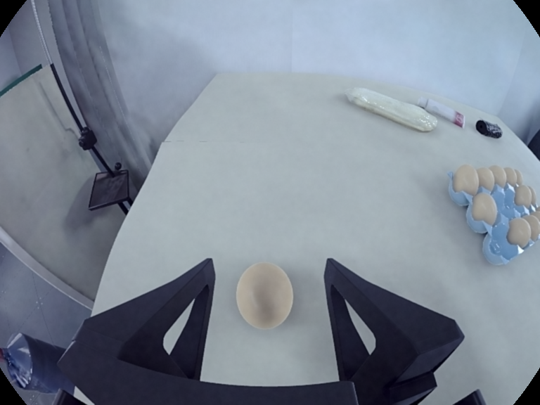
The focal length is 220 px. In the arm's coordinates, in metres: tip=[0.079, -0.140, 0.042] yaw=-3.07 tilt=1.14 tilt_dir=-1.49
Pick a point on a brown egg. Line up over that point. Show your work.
Brown egg: at (264, 282)
Going straight down, the gripper lands at: (270, 285)
Gap right in the image ≈ -0.004 m
Gap up in the image ≈ 0.002 m
Image right, in the arm's axes = (cos(yaw), sin(yaw)) = (cos(-3.07), sin(-3.07)) = (-0.997, -0.072)
Image up, in the arm's axes = (-sin(yaw), cos(yaw)) = (0.072, -0.997)
Move = gap right × image right + gap up × image up = -0.004 × (-0.997, -0.072) + 0.002 × (0.072, -0.997) = (0.004, -0.002) m
Target = tip + move = (0.079, -0.140) + (0.004, -0.002) = (0.083, -0.142) m
Length of the move = √(0.004² + (-0.002)²) = 0.004 m
Lined up to begin with (within 0.02 m)? 0.004 < 0.02, so yes
